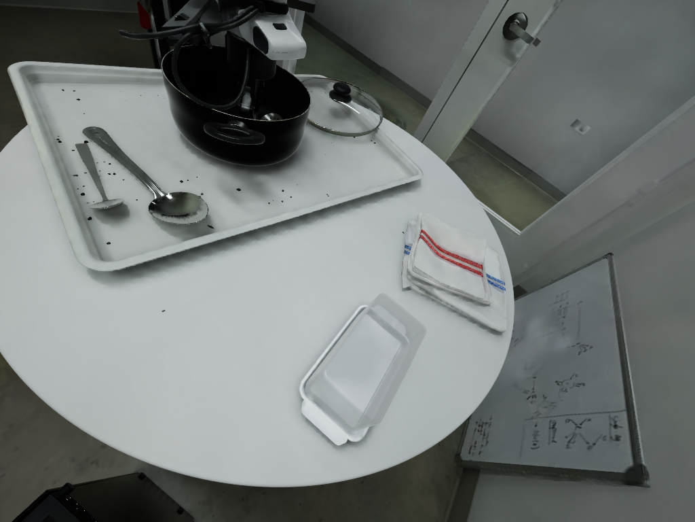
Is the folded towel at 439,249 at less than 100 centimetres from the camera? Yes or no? Yes
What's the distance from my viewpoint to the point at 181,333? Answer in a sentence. The depth of the point at 181,333 is 31.9 centimetres.
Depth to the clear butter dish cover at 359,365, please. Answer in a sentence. The clear butter dish cover at 359,365 sits 28.6 centimetres from the camera.
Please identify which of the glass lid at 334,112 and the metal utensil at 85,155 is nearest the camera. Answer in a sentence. Comparing the glass lid at 334,112 with the metal utensil at 85,155, the nearer to the camera is the metal utensil.
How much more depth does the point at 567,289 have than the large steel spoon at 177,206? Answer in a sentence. The additional distance from the camera to the point at 567,289, beyond the large steel spoon at 177,206, is 78.1 centimetres.
